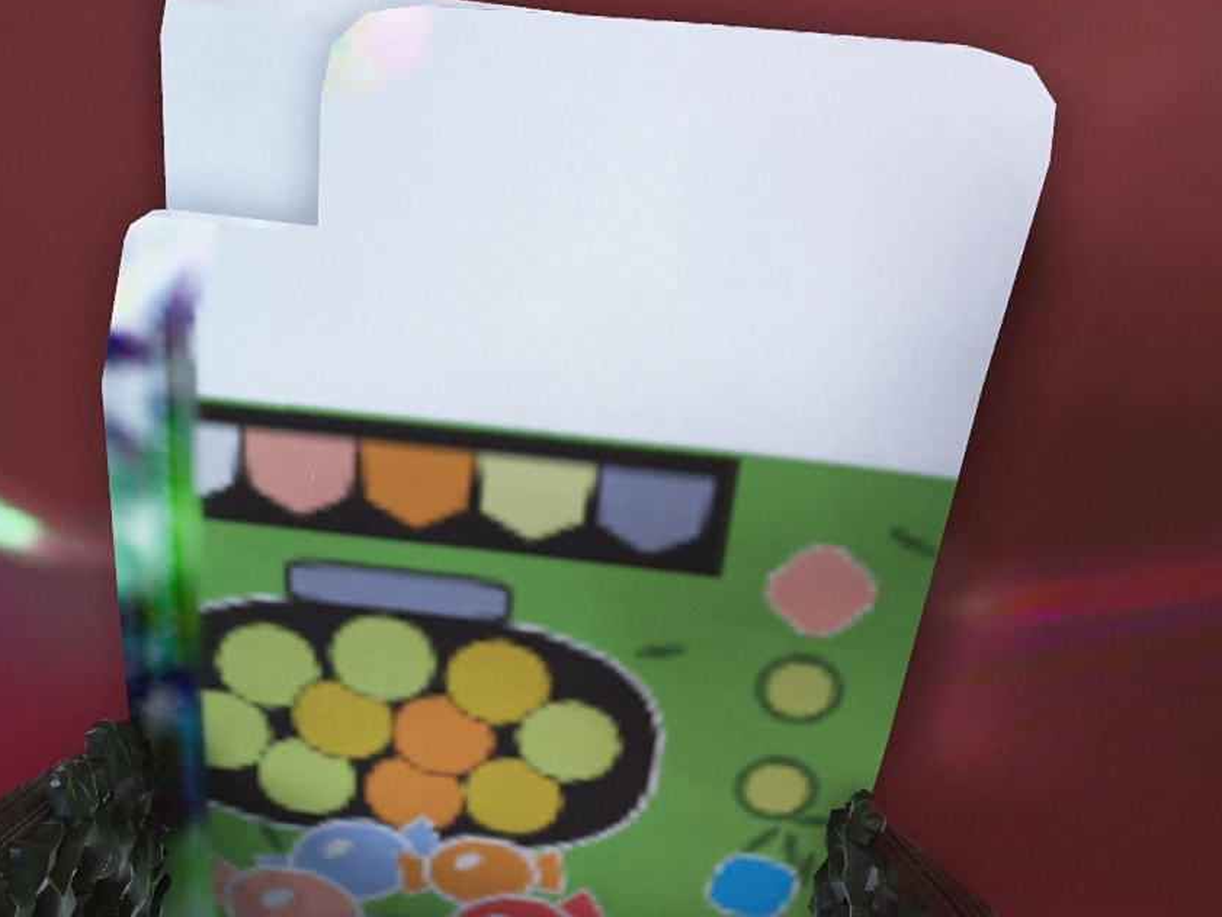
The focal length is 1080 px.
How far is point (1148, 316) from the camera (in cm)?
9.2
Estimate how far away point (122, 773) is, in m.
0.083
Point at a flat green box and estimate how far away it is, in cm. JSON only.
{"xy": [404, 435], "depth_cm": 7.6}
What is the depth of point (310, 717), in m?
0.087
